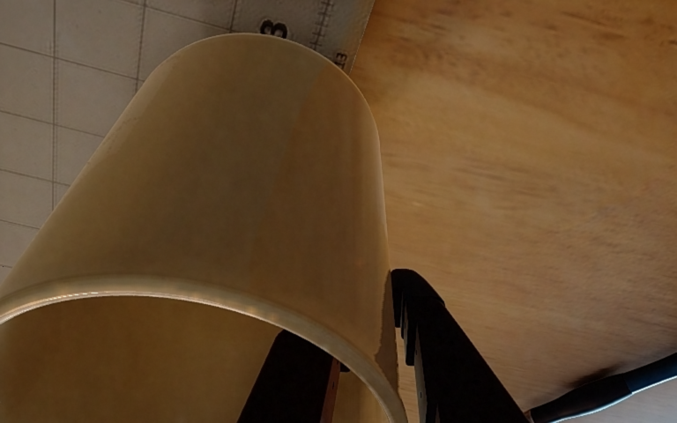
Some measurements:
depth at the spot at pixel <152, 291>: 92 millimeters.
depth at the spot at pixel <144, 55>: 205 millimeters.
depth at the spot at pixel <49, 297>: 94 millimeters.
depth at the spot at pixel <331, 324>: 99 millimeters.
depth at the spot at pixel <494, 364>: 300 millimeters.
